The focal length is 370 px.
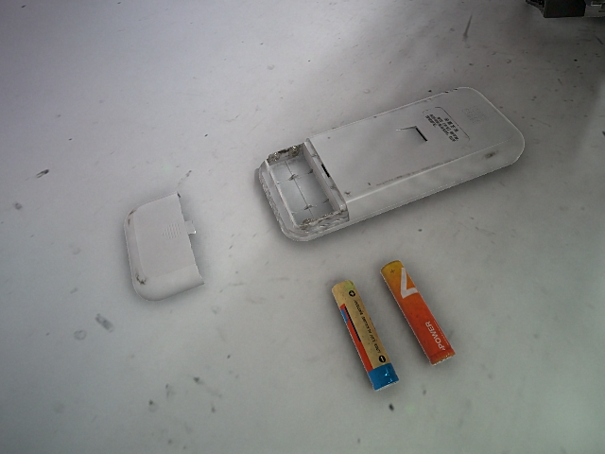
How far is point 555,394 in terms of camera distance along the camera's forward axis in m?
0.138

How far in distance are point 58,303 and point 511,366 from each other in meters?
0.199

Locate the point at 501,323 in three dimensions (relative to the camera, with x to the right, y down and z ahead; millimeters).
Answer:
(84, 40, 153)

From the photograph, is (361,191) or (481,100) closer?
(361,191)

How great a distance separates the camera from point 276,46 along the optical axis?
266 mm

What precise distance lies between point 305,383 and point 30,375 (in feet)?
0.380

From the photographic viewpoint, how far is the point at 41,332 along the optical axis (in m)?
0.163

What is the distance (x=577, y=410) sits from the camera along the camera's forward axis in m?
0.135

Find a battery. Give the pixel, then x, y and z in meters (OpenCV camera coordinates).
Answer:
(374,365), at (0.027, 0.052, 0.138)

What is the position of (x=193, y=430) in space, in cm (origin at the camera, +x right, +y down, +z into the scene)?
(-4.2, 7.8, 13.9)

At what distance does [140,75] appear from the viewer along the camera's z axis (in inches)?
10.15

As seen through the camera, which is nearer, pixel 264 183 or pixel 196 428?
pixel 196 428

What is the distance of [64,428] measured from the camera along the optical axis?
142 mm

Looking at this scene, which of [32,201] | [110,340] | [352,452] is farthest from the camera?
[32,201]

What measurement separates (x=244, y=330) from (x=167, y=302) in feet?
0.128

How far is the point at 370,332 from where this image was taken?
0.144m

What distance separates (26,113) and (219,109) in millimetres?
131

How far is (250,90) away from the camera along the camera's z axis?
0.242 metres
